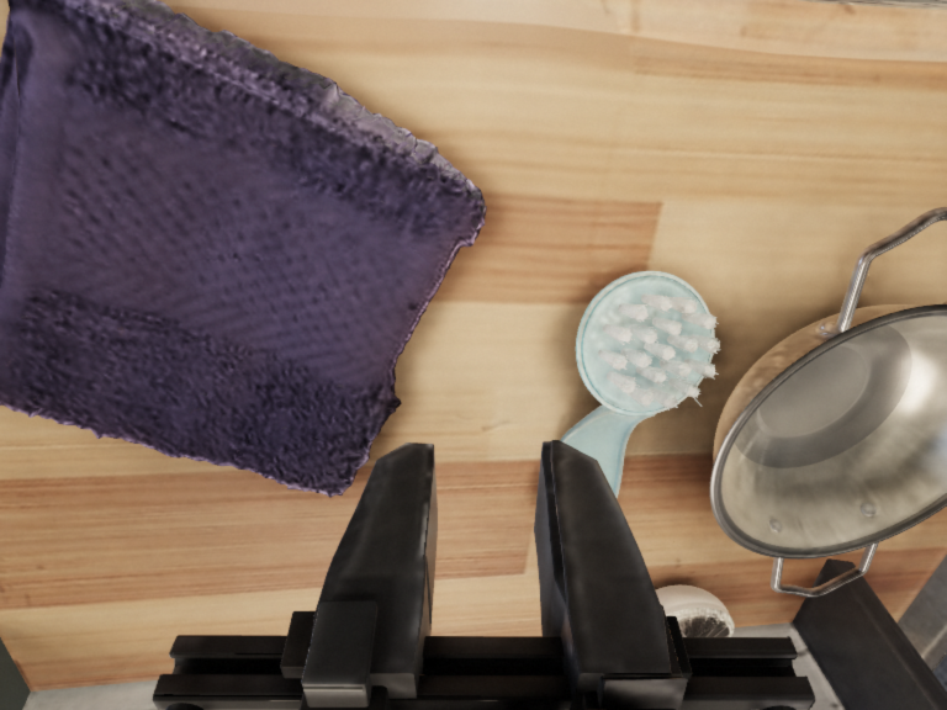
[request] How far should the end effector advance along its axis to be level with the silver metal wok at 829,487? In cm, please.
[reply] Approx. 5.9 centimetres
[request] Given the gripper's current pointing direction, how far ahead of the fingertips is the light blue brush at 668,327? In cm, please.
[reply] Approx. 4.3 centimetres
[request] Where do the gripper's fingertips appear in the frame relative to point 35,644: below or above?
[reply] Above
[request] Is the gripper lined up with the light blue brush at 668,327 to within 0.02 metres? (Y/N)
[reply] N
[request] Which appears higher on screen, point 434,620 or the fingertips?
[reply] The fingertips
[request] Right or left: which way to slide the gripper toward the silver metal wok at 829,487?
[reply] Right
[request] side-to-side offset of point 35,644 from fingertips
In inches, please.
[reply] 6.4 inches left
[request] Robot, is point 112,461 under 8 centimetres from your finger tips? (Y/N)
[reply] N
